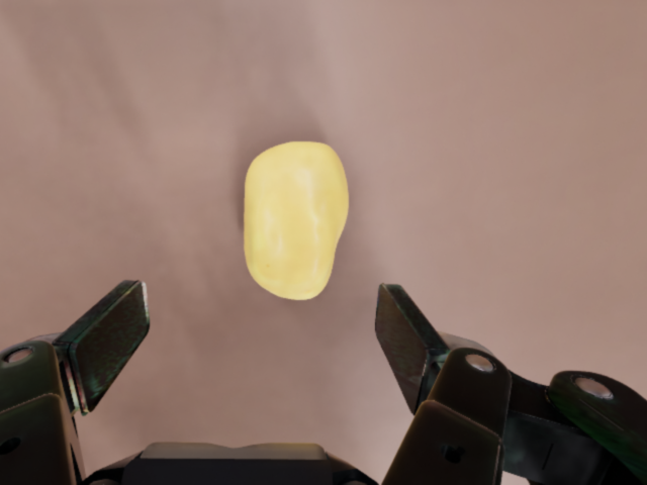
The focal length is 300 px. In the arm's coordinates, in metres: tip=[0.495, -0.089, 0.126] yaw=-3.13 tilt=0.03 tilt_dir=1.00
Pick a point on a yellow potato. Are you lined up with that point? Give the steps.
Yellow potato: pixel (297, 206)
Spot straight below the gripper: (270, 258)
Error right in the image ≈ 0.013 m
Error up in the image ≈ 0.027 m
Image right, in the arm's axes = (cos(yaw), sin(yaw)) = (cos(-3.13), sin(-3.13)) = (-1.000, -0.012)
Image up, in the arm's axes = (-sin(yaw), cos(yaw)) = (0.012, -1.000)
Move = error right × image right + error up × image up = 0.013 × (-1.000, -0.012) + 0.027 × (0.012, -1.000) = (-0.013, -0.027) m
New position = tip + move = (0.495, -0.089) + (-0.013, -0.027) = (0.482, -0.116) m
Length of the move = √((-0.013)² + (-0.027)²) = 0.030 m
Lined up (within 0.02 m)? 0.030 ≥ 0.02, so no
